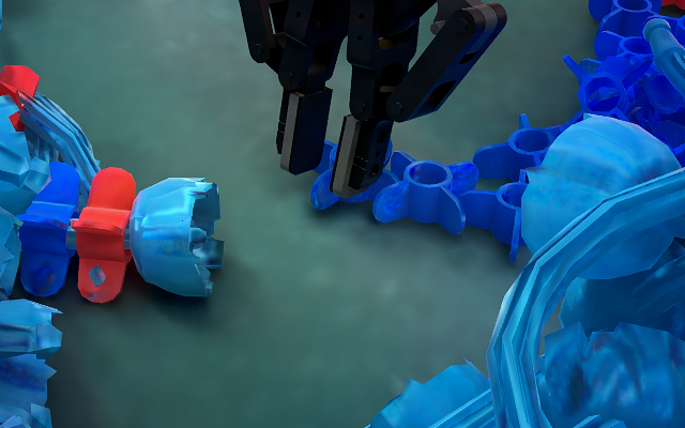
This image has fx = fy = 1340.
What's the 3D distance the light blue toy at 166,244 to the light blue tube at 660,39?
A) 246mm
B) 499mm
Answer:
A)
Estimate, in the real 3D scene, the distance from the spot at 196,382 to the blue connector at 435,198.
A) 230mm
B) 146mm
Answer:
B)
Let me know whether the blue connector at 435,198 is farther from the camera than 400mm.
A) No
B) Yes
Answer:
B)
